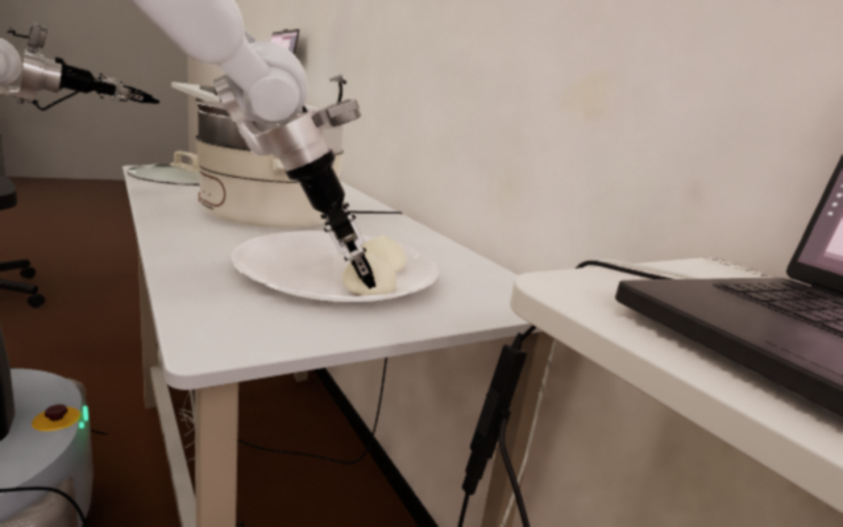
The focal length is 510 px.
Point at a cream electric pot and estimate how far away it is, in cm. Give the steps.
Pixel: (233, 208)
Opposite edges: (257, 226), (264, 180)
Span in the image = √((264 - 257)² + (226 - 180)²) = 47 px
Real span ≈ 9.3 cm
Depth = focal length · real span / span in the image = 510 · 9.3 / 47 = 100.9 cm
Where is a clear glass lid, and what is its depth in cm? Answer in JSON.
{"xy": [173, 171], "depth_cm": 134.6}
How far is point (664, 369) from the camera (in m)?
0.319
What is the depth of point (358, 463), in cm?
149.5
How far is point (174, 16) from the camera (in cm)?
51.1
